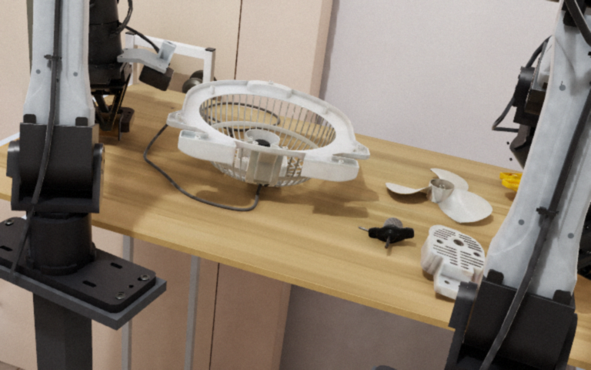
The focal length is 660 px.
Checking: how far is the white fan housing seen at column 331, row 166 from my camera right now?
1: 82.4 centimeters
2: 209.0 centimeters
3: 333.1 centimeters
4: 131.2 centimeters
Answer:
1: 82.4 centimeters
Distance of the white fan blade seen at column 452, row 193 from camera < 50 centimeters?
1: No
2: Yes
Answer:
1: No
the spot at pixel column 388, row 331 further from lens than the rotor seen at column 388, row 233
1: No
2: Yes
Answer:
2: Yes
Where along the depth axis is the brown motor block seen at column 125, row 119, counting from the camera?
1: 99.1 centimeters
2: 20.6 centimeters
3: 45.2 centimeters
Answer:
1: 99.1 centimeters
